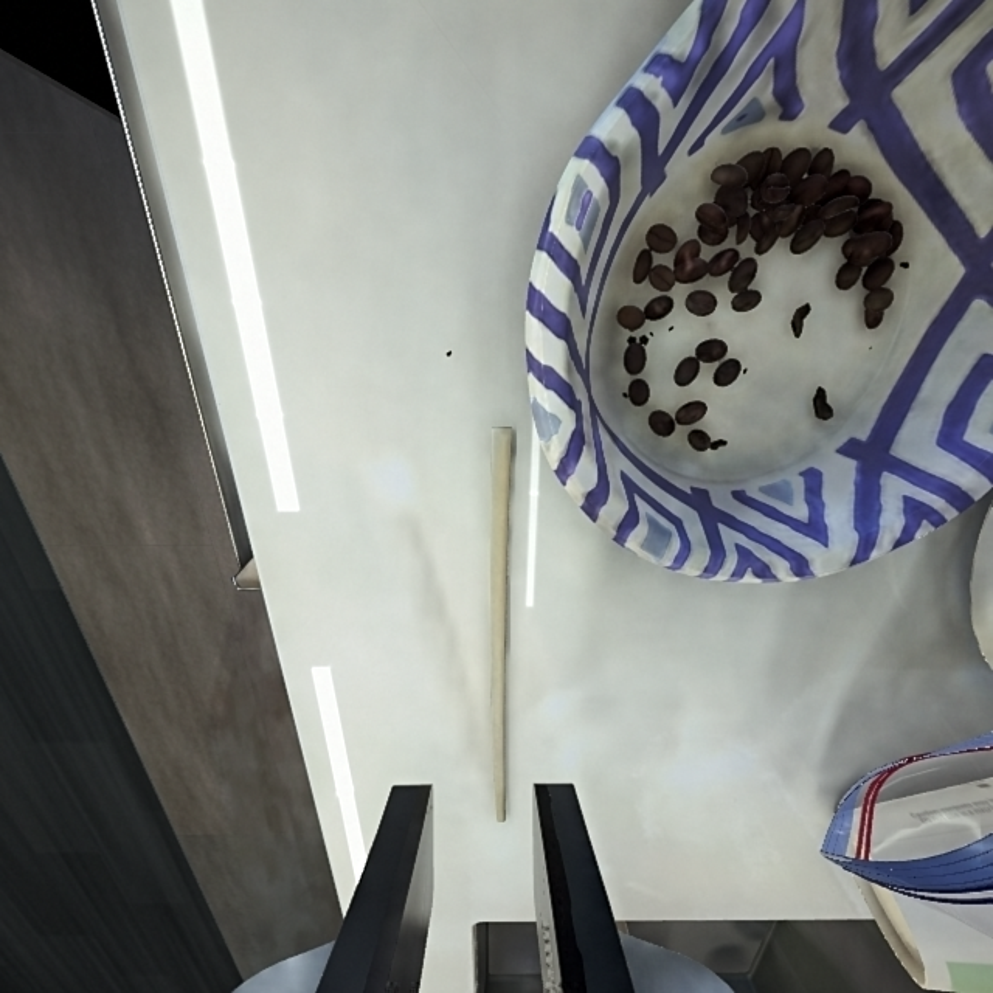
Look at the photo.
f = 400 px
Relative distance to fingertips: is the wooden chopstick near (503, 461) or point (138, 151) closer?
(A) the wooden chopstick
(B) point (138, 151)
A
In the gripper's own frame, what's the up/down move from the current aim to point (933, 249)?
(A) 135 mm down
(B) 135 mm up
B
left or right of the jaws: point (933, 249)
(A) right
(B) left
A
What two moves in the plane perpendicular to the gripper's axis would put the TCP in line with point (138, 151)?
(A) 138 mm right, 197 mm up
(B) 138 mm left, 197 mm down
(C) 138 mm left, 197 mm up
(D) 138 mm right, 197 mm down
C
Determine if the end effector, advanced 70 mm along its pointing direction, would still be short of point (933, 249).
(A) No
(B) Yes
A
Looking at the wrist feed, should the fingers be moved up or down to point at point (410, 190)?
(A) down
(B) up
B
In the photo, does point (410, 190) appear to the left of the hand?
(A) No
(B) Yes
B
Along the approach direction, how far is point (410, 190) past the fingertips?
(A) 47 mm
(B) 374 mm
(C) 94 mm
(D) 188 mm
A
